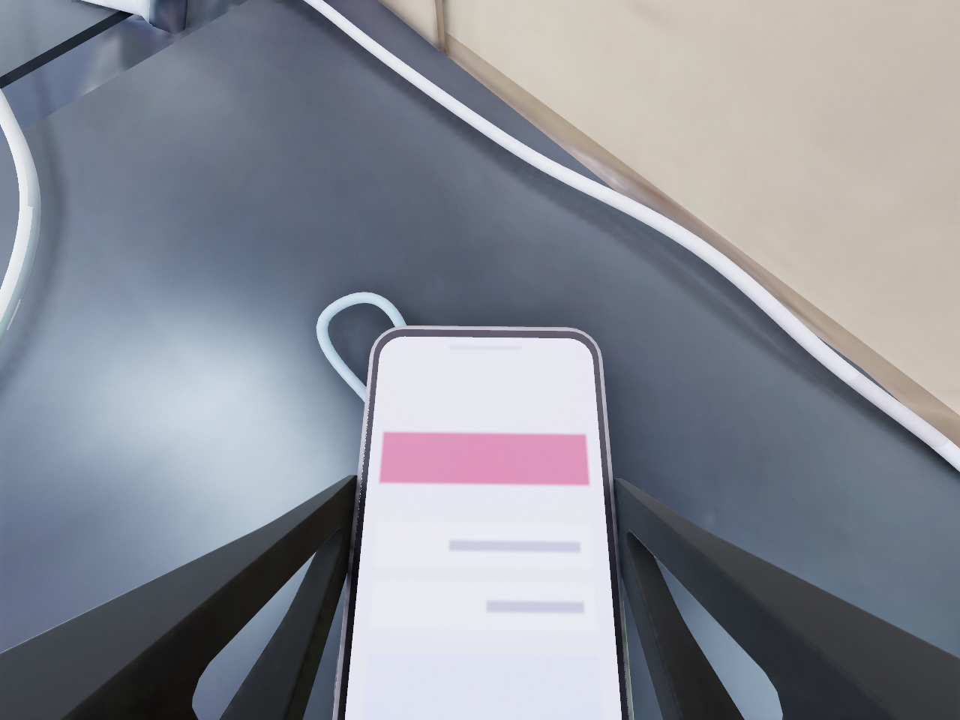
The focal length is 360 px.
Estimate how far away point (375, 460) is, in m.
0.107
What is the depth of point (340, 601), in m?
0.142
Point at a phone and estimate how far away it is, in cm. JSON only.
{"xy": [508, 619], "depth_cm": 9.6}
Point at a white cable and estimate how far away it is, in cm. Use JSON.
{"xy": [826, 355], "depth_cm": 14.7}
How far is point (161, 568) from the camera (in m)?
0.147
